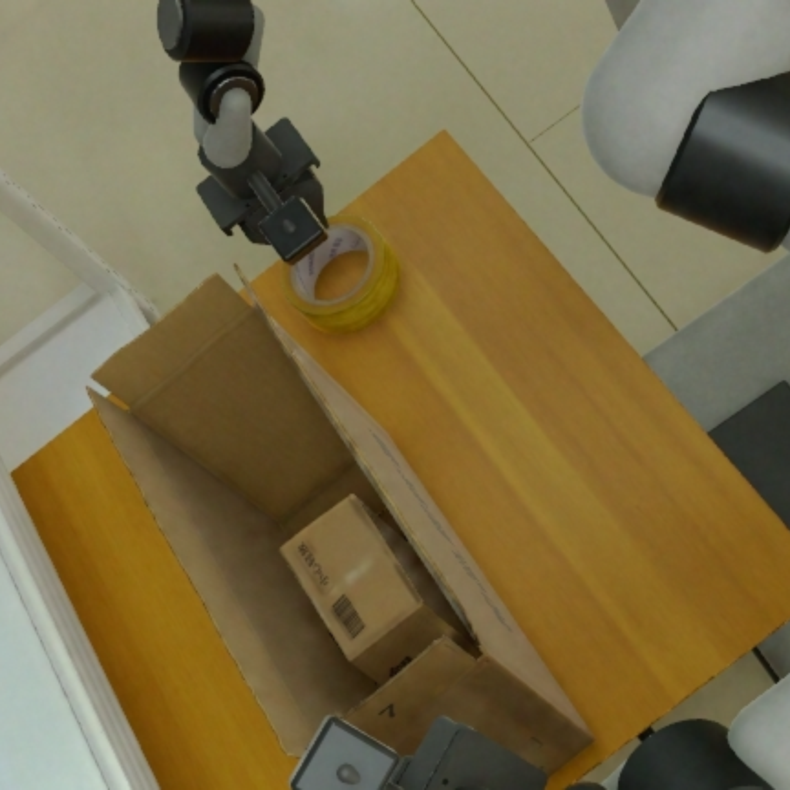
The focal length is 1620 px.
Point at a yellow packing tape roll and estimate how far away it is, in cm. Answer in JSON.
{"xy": [342, 322], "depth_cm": 150.3}
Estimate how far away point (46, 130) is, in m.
2.566
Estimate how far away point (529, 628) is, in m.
1.344
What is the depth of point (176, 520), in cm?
115.5
